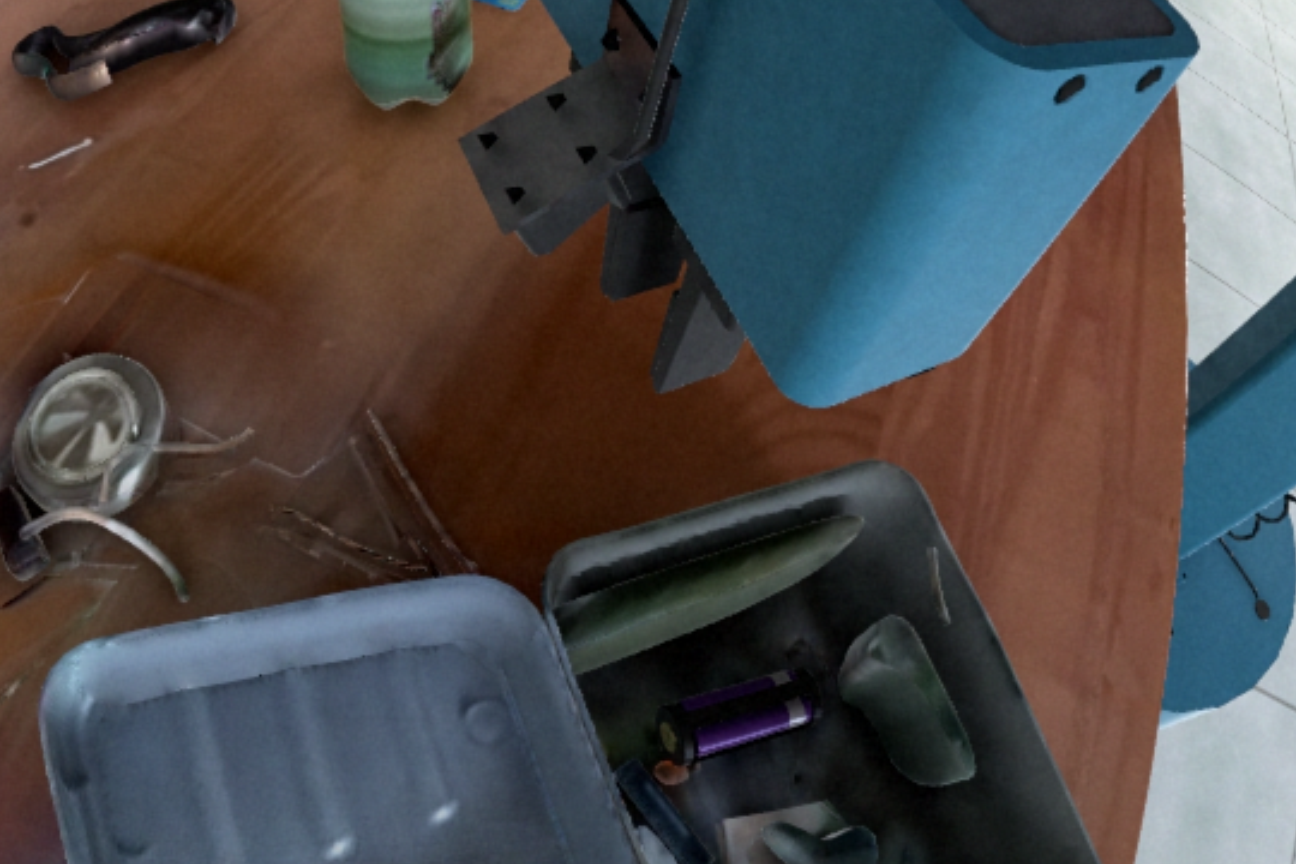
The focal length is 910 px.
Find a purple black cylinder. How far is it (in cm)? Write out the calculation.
Position in the image: (709, 721)
Edge pixels: (660, 739), (820, 693)
Size in pixels = √((820 - 660)² + (739 - 693)²) = 166 px
Real size ≈ 5.6 cm
Depth = focal length × real size / size in pixels = 910 × 5.6 / 166 = 30.7 cm
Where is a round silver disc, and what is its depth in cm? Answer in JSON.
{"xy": [114, 435], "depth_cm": 28.4}
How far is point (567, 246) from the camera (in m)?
0.394
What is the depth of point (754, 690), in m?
0.297
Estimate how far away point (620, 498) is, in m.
0.345
